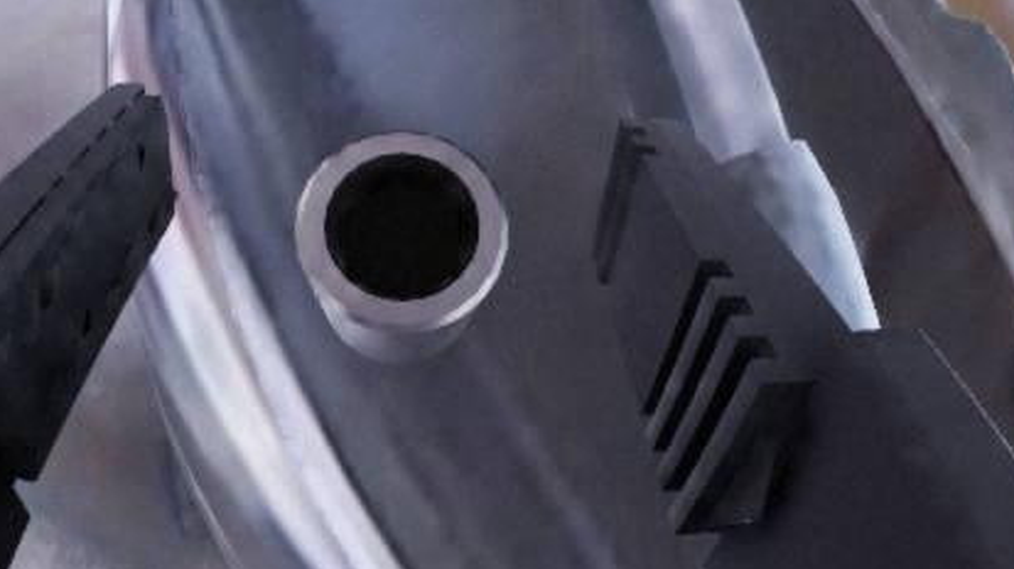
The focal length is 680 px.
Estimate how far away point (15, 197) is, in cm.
4.5
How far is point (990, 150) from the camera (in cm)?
13.1
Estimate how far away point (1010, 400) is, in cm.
11.5
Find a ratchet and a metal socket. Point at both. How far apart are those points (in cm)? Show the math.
Ratchet: at (725, 111), depth ≈ 10.8 cm
Metal socket: at (423, 246), depth ≈ 8.8 cm
Gap in the image plane ≈ 5.6 cm
Depth gap = 10.8 - 8.8 = 2.0 cm
Distance = sqrt(gap in the image plane^2 + depth gap^2) = sqrt(5.6^2 + 2.0^2) = 5.9 cm
